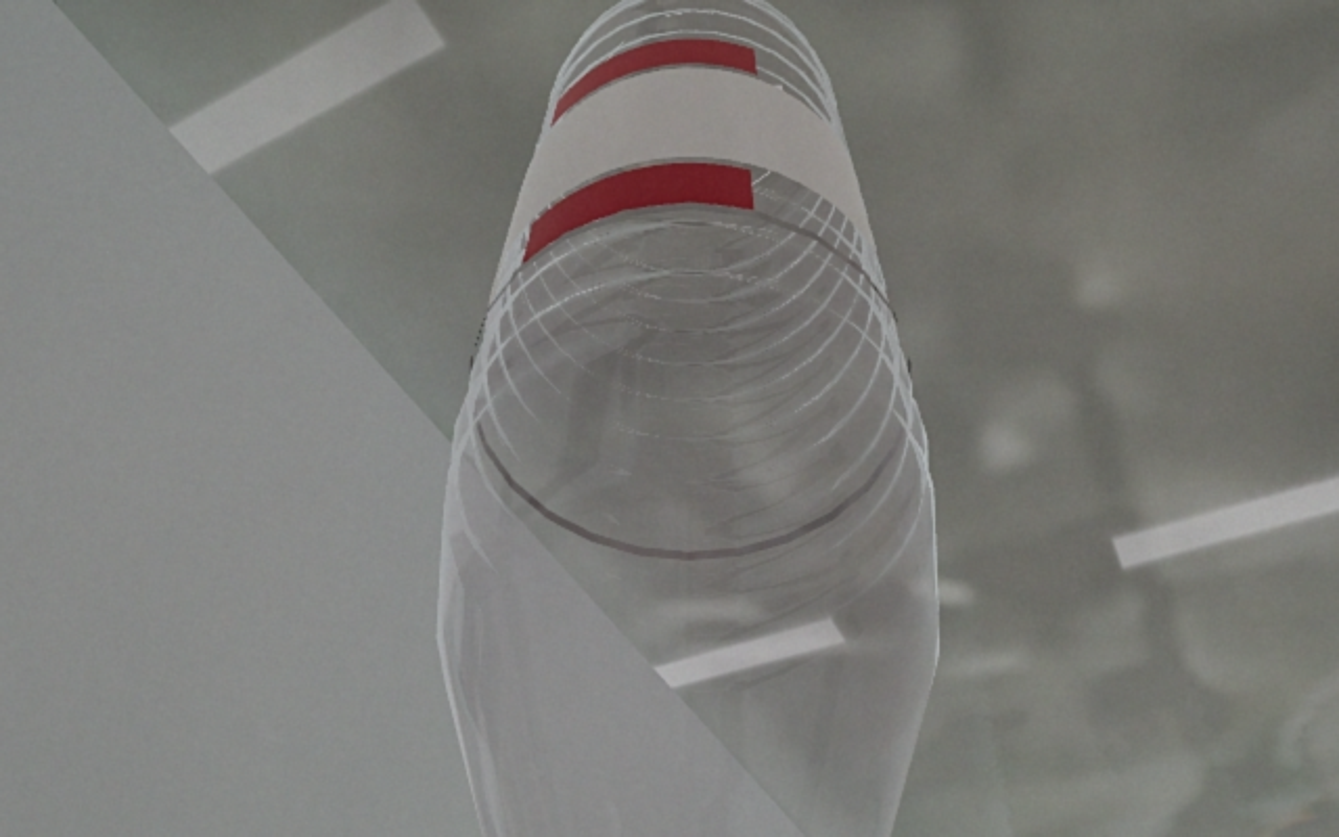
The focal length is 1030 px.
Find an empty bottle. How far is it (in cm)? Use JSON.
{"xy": [716, 597], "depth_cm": 9.2}
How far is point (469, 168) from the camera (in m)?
0.261
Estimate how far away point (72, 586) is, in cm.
18.9
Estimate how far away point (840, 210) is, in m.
0.148
